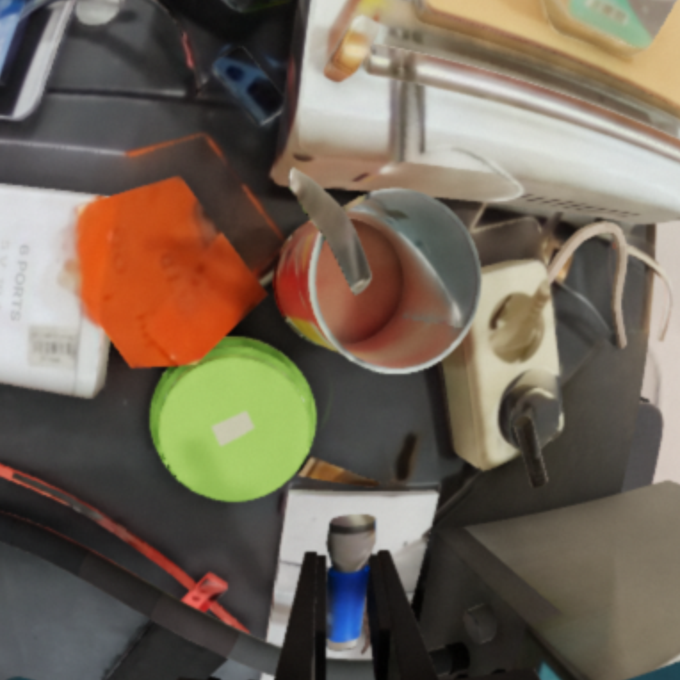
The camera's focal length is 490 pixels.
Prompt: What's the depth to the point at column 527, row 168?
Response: Roughly 198 mm.

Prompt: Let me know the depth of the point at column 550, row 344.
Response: Roughly 257 mm.

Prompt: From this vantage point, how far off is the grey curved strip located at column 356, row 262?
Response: Roughly 180 mm.

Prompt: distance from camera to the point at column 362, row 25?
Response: Roughly 126 mm.

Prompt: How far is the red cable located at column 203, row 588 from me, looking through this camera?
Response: Roughly 242 mm.

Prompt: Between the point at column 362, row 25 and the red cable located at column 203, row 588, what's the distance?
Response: Roughly 273 mm.

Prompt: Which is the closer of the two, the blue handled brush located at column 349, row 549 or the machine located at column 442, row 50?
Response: The blue handled brush.

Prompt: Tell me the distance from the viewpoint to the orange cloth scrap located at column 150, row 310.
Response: Roughly 199 mm.

